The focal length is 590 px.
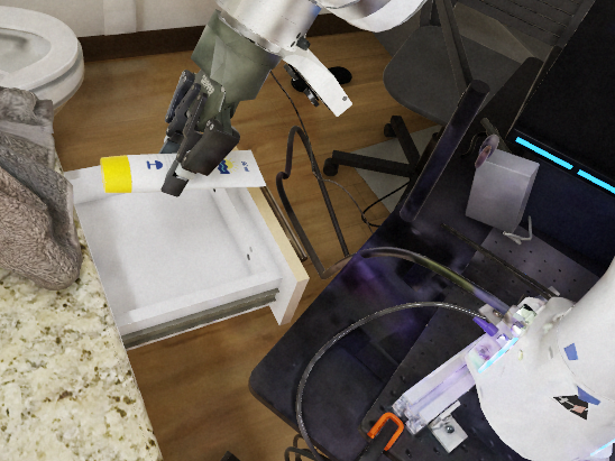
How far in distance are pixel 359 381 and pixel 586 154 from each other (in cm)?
47.1

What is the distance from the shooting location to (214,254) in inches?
31.84

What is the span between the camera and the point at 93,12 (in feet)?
6.248

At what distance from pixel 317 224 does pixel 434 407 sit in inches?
46.14

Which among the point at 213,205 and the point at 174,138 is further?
the point at 213,205

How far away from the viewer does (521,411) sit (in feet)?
2.102

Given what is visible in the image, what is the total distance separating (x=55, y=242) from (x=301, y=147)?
149.7cm

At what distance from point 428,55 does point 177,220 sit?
3.544ft

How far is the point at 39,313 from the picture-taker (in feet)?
1.866

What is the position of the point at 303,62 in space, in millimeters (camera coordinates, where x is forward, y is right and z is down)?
(553, -4, -157)

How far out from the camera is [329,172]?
6.366 feet

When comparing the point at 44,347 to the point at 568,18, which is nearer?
the point at 44,347

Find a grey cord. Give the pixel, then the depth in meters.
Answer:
[308, 369], 0.695 meters

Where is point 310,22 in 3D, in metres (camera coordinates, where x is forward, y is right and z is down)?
(0.527, 0.002, -0.185)

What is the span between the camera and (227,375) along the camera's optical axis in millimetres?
1454

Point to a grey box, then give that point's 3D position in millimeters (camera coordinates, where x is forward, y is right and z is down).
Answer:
[502, 174], at (874, 285, -82)

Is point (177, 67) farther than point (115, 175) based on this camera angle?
Yes

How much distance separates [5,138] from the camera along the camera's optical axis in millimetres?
642

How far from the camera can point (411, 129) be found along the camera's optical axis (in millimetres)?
2209
